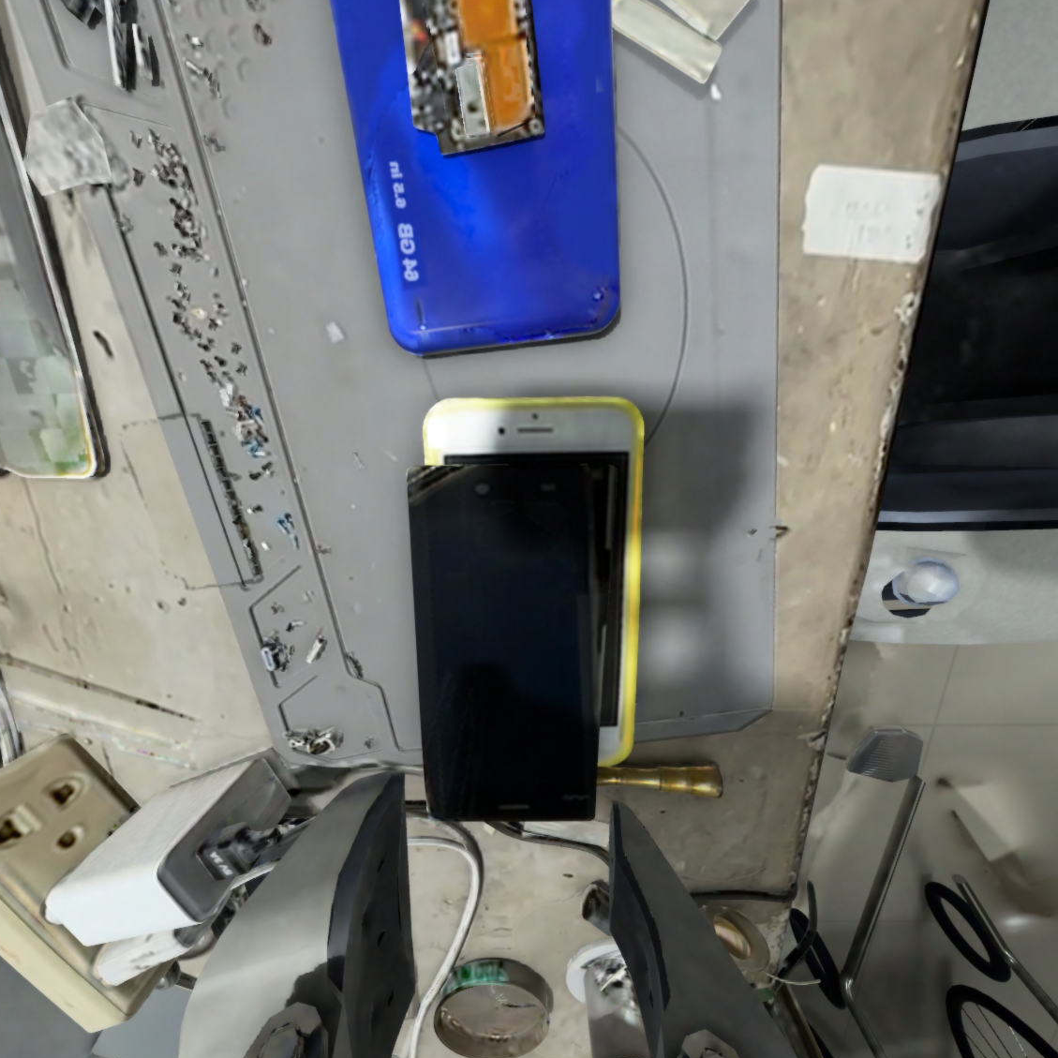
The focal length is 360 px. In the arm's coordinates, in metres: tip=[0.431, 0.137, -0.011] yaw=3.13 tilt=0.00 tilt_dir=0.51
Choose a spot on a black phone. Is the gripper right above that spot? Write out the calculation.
Black phone: at (482, 536)
Where the gripper would land: (515, 710)
Error right in the picture ≈ -0.011 m
Error up in the picture ≈ 0.066 m
Picture right, in the arm's axes = (cos(yaw), sin(yaw)) = (cos(3.13), sin(3.13)) = (-1.000, 0.012)
Picture up, in the arm's axes = (-sin(yaw), cos(yaw)) = (-0.012, -1.000)
Move = error right × picture right + error up × picture up = -0.011 × (-1.000, 0.012) + 0.066 × (-0.012, -1.000) = (0.010, -0.066) m
New position = tip + move = (0.431, 0.137) + (0.010, -0.066) = (0.441, 0.071) m
Distance to move = √(0.010² + (-0.066)²) = 0.067 m
Lined up (within 0.02 m)? 0.067 ≥ 0.02, so no
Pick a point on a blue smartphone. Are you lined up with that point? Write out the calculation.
Blue smartphone: at (528, 252)
Where the gripper would land: (515, 710)
Error right in the picture ≈ 0.003 m
Error up in the picture ≈ 0.152 m
Picture right, in the arm's axes = (cos(yaw), sin(yaw)) = (cos(3.13), sin(3.13)) = (-1.000, 0.012)
Picture up, in the arm's axes = (-sin(yaw), cos(yaw)) = (-0.012, -1.000)
Move = error right × picture right + error up × picture up = 0.003 × (-1.000, 0.012) + 0.152 × (-0.012, -1.000) = (-0.005, -0.152) m
New position = tip + move = (0.431, 0.137) + (-0.005, -0.152) = (0.426, -0.015) m
Distance to move = √((-0.005)² + (-0.152)²) = 0.152 m
Lined up (within 0.02 m)? 0.152 ≥ 0.02, so no
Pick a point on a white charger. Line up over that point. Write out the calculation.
White charger: at (202, 860)
Where the gripper would land: (515, 710)
Error right in the picture ≈ -0.110 m
Error up in the picture ≈ -0.048 m
Picture right, in the arm's axes = (cos(yaw), sin(yaw)) = (cos(3.13), sin(3.13)) = (-1.000, 0.012)
Picture up, in the arm's axes = (-sin(yaw), cos(yaw)) = (-0.012, -1.000)
Move = error right × picture right + error up × picture up = -0.110 × (-1.000, 0.012) + (-0.048) × (-0.012, -1.000) = (0.111, 0.047) m
New position = tip + move = (0.431, 0.137) + (0.111, 0.047) = (0.542, 0.184) m
Distance to move = √(0.111² + 0.047²) = 0.121 m
Already lined up (within 0.02 m)? 0.121 ≥ 0.02, so no
